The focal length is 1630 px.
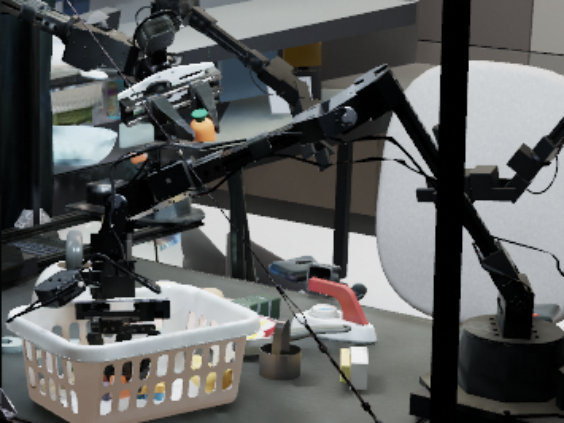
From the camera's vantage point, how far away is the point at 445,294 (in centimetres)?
155.0

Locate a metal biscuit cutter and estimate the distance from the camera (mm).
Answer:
(282, 363), 2121 mm

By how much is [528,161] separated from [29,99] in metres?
0.862

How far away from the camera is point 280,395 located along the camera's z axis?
2.072 meters

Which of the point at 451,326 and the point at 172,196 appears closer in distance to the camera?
the point at 451,326

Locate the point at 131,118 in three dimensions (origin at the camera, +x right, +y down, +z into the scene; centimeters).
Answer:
(-20.8, -12.8, 224.2)

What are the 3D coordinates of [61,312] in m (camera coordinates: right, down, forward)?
(-0.276, 0.126, 2.032)

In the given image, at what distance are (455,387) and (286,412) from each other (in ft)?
1.542

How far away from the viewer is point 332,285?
2320 millimetres

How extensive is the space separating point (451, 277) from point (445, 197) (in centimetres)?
7.5

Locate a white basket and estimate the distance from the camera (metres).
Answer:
[84, 399], 1.890 metres

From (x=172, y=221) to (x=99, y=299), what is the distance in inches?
36.00

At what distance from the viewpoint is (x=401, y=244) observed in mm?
3137

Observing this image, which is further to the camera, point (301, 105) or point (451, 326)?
point (301, 105)

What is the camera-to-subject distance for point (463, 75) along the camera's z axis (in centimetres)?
152.3

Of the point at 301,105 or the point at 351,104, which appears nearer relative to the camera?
the point at 351,104

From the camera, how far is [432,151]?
1.937 metres

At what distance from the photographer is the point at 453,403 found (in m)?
1.577

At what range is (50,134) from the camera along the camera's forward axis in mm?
2998
